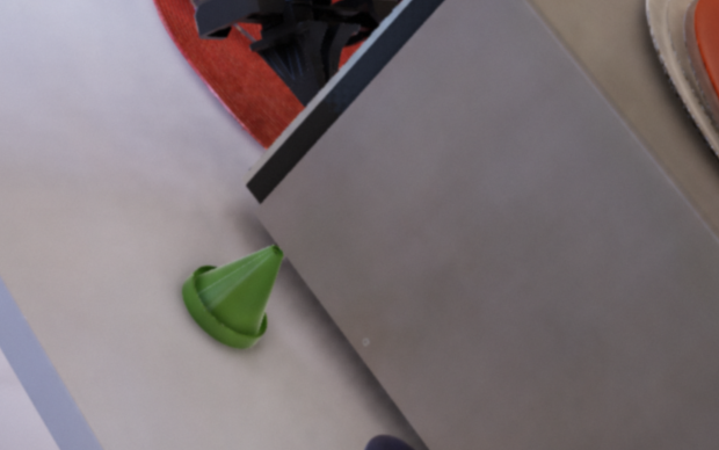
Operator: Is the green funnel at (211, 302) or is the surface at (259, 35) the farther one from the camera?
Options: the green funnel at (211, 302) | the surface at (259, 35)
Robot: the surface at (259, 35)
Operator: From this vantage point, how far off is the surface at (470, 181)?
Options: 3.2 ft | 6.0 ft | 1.7 ft
Robot: 6.0 ft
Operator: From the camera, how far is the surface at (428, 53)?
Options: 6.1 ft | 3.8 ft
Robot: 6.1 ft
Operator: Judging from the image, how far is the green funnel at (211, 302) from the surface at (428, 53)?
Options: 0.2 ft | 1.6 ft | 0.8 ft | 0.4 ft
Robot: 0.8 ft
Operator: How far is the surface at (377, 179) from the surface at (317, 234)?
Options: 1.0 ft | 0.5 ft | 0.1 ft | 0.2 ft
Robot: 0.2 ft
Operator: Please tell me the depth of the surface at (109, 198) as seen from the camera.
Options: 3.7 ft | 2.3 ft | 1.4 ft | 6.2 ft
Robot: 6.2 ft
Operator: How much distance separates the camera from the surface at (317, 234)?
Options: 1.7 ft | 12.2 ft | 3.2 ft | 6.3 ft
Robot: 6.3 ft
Operator: what is distance of the surface at (377, 179) to the camera
Options: 2.1 ft | 3.6 ft | 6.2 ft
Robot: 6.2 ft
